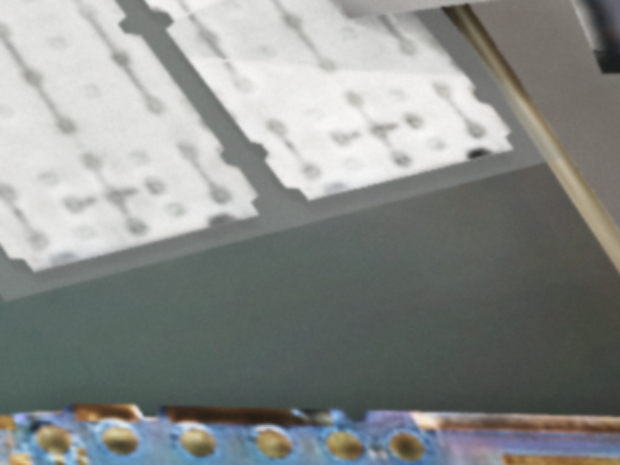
How much is the distance from the spot at pixel x=250, y=125 to the spot at pixel x=555, y=429? (Unit: millimetres) Number only.
79

Roughly how far is the spot at pixel x=408, y=138 from the spot at pixel x=178, y=417 in the actual scene? (Unit: millimetres) Number only.
88

Determine whether the spot at pixel x=23, y=454 is positioned at a distance of less than 300 millimeters from the camera.
No.

Distance between the spot at pixel x=208, y=446 and the spot at pixel x=397, y=88 please
(Unit: millimetres) Number only.
101

Looking at this photo, what's the depth of the spot at pixel x=397, y=88? (Unit: millimetres) Number only.
589

Work out how far the spot at pixel x=408, y=138 is from the camera's viewpoint. (Unit: millimetres) Number only.
580

